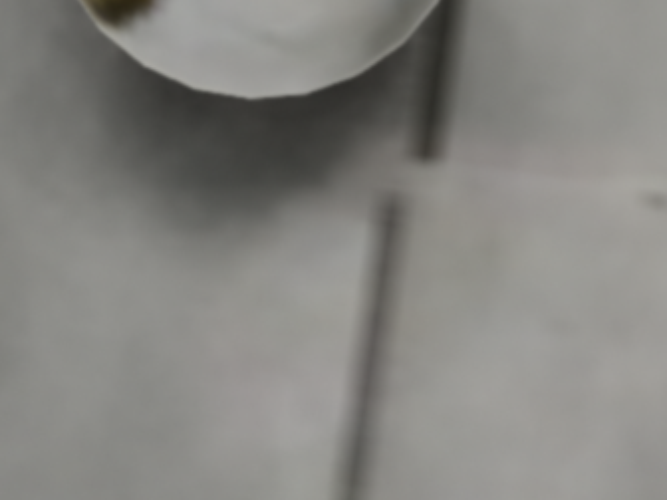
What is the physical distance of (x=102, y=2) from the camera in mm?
307

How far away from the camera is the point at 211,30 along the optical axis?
300 millimetres

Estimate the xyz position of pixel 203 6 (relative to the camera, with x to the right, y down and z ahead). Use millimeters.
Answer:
(-18, -34, 297)

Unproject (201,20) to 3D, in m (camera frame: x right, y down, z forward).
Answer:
(-0.019, -0.032, 0.299)

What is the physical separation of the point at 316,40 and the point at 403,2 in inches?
0.56

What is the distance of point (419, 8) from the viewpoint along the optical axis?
313 mm

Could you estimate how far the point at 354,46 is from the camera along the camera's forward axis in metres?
0.31

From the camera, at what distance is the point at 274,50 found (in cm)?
30.3

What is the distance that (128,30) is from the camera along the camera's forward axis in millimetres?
309

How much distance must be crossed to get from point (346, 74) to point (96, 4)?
1.51 inches

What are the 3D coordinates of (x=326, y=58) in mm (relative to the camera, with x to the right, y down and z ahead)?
(-1, -28, 308)

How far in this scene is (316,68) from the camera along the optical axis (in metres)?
0.31

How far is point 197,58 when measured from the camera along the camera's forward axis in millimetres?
306

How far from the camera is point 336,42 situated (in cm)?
30.5
